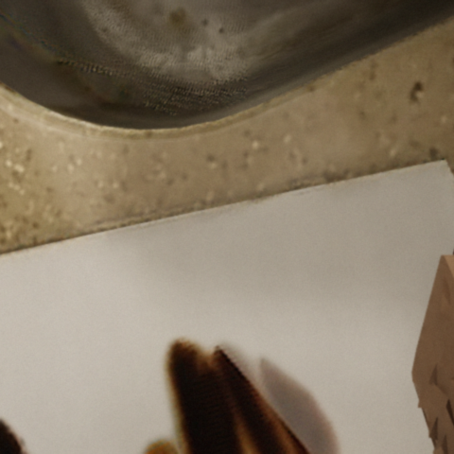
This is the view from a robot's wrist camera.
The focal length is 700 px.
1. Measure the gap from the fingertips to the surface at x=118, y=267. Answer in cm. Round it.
11 centimetres
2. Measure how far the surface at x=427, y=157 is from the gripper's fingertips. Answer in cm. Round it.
13 centimetres
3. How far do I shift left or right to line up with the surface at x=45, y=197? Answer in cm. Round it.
Left by 4 centimetres
